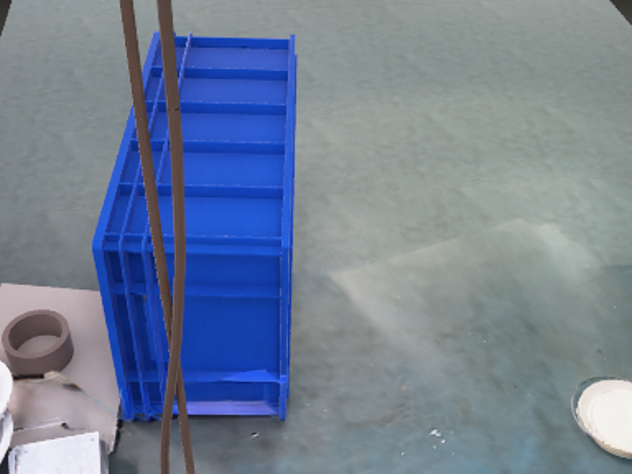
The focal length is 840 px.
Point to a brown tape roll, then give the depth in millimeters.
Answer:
[35,318], 1224 millimeters

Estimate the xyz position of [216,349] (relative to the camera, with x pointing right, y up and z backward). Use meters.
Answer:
(-0.129, -0.146, -1.081)

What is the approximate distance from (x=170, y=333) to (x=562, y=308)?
0.944 meters

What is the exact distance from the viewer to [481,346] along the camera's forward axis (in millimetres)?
1269

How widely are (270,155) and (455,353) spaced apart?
0.418 m

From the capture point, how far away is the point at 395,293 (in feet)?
4.422

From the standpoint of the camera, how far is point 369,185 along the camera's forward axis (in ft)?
5.118

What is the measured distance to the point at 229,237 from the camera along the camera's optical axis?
949 millimetres

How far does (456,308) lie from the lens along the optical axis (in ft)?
4.354

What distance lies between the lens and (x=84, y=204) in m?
1.494

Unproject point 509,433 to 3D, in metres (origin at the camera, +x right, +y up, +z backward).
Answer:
(0.264, -0.269, -1.151)

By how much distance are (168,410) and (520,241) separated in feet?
3.284

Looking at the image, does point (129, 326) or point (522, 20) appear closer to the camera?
point (129, 326)

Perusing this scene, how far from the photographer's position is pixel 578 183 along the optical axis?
1.581 meters

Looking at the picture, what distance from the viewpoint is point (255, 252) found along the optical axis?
0.948 meters

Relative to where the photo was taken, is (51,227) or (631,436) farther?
(51,227)

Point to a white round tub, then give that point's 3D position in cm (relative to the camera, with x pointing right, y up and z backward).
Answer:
(606, 405), at (40.4, -23.5, -117.8)

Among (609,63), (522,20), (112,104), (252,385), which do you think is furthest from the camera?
(522,20)

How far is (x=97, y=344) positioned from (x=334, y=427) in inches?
14.79
